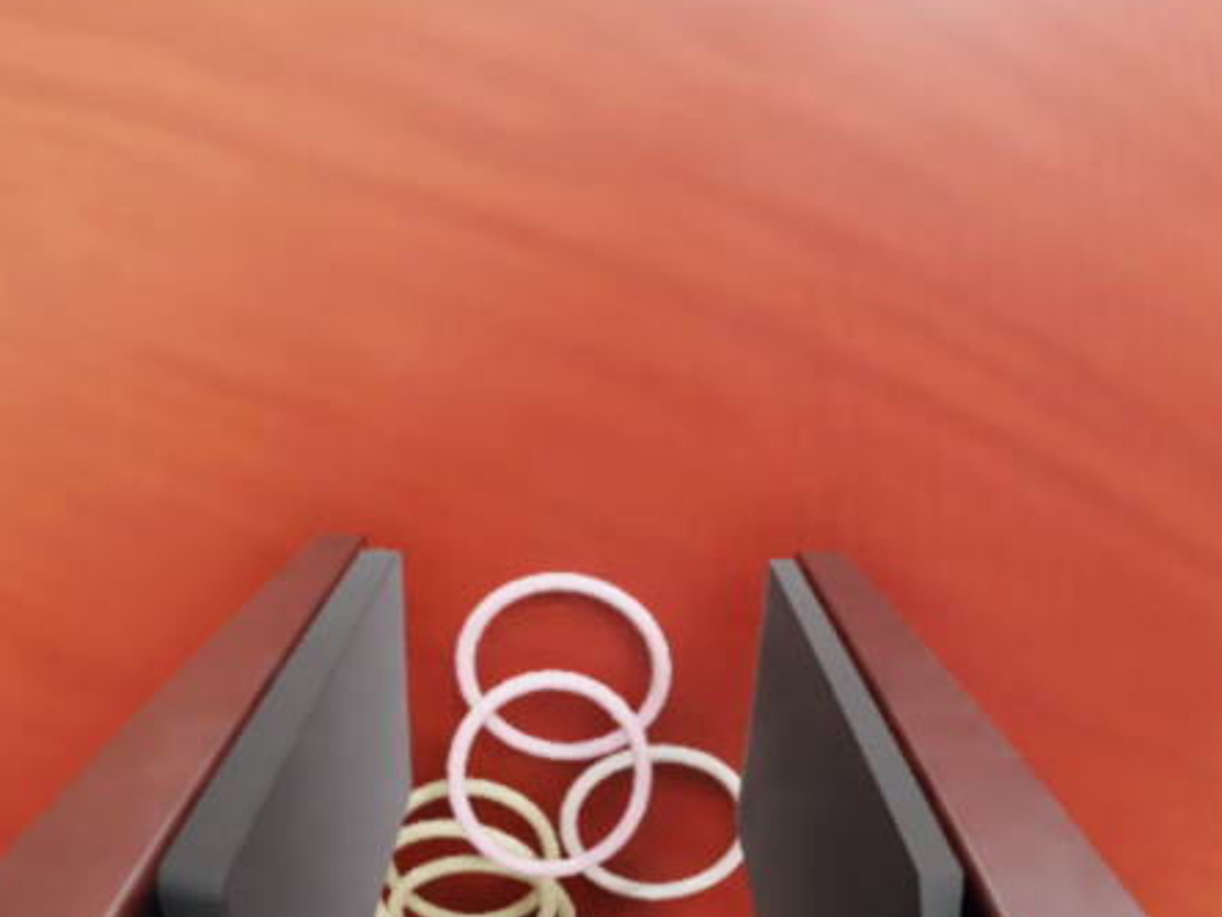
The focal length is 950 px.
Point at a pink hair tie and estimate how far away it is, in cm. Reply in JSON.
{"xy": [527, 681], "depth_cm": 8.9}
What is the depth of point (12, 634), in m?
0.095
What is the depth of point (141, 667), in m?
0.095
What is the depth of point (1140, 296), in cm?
7.7
